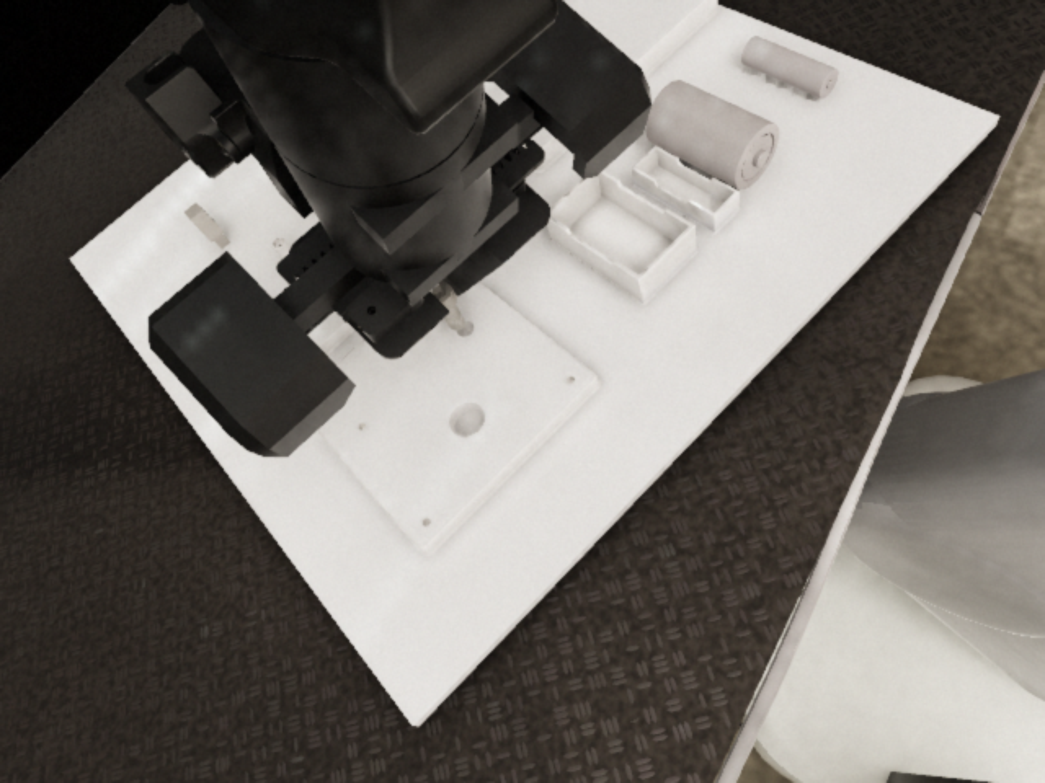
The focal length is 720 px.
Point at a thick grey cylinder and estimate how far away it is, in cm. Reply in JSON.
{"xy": [675, 110], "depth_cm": 35.3}
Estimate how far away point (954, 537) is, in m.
0.502
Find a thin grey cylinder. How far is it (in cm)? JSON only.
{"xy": [804, 77], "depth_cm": 36.7}
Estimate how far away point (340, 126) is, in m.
0.149
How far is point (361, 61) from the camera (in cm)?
11.8
